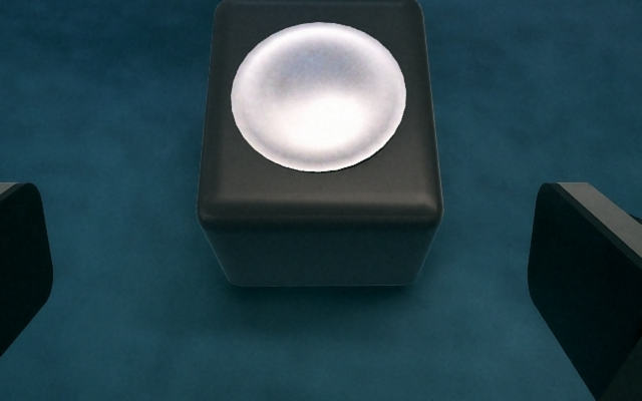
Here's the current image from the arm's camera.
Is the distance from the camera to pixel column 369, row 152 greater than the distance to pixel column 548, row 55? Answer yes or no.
No.
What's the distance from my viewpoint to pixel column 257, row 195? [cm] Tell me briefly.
13.9 cm or so.
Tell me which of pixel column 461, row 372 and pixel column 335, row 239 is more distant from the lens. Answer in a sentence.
I think pixel column 461, row 372.
